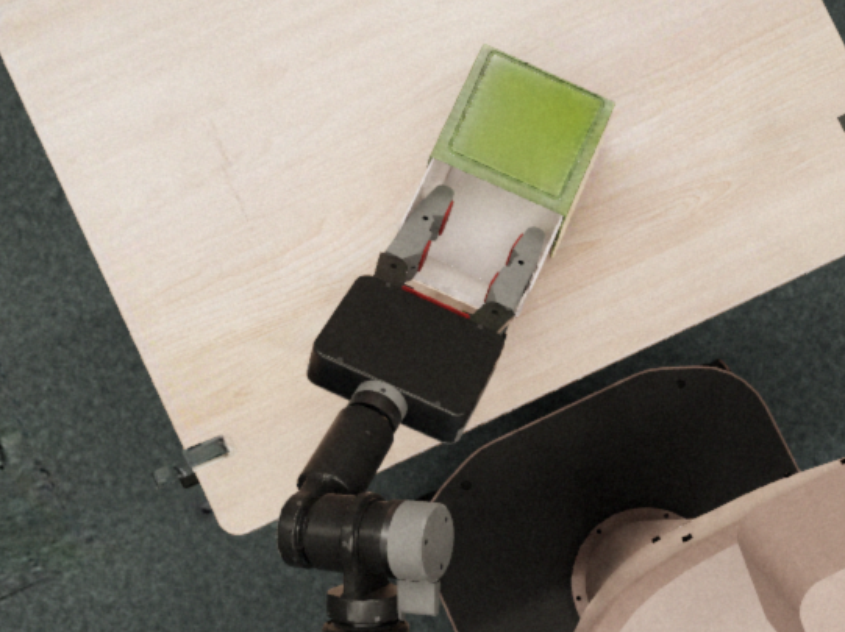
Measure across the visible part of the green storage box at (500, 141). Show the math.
True size ≈ 14.2 cm
Endpoints: (448, 118), (585, 180)
Size in pixels = sqrt((585 - 448)^2 + (180 - 118)^2) = 150 px
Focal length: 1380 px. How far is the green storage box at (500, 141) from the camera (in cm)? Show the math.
Distance from the camera = focal length * true size / size in pixels = 1380 * 14.2 / 150 = 130.6 cm
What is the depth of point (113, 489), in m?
1.970
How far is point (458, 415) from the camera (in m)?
1.164
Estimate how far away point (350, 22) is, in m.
1.433
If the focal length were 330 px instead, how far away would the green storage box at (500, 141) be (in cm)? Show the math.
Distance from the camera = focal length * true size / size in pixels = 330 * 14.2 / 150 = 31.2 cm
